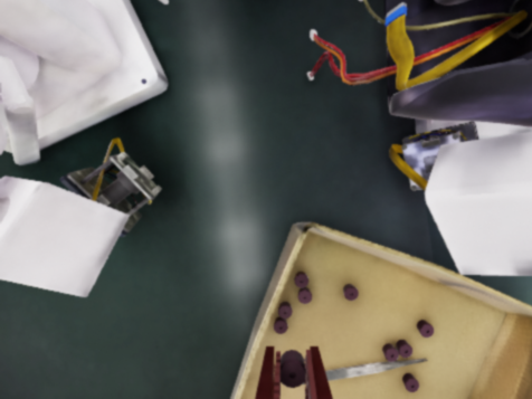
Horizontally, the steel tweezers is offset from the gripper to the right.
Looking through the camera, the steel tweezers is about 0.271 metres away.
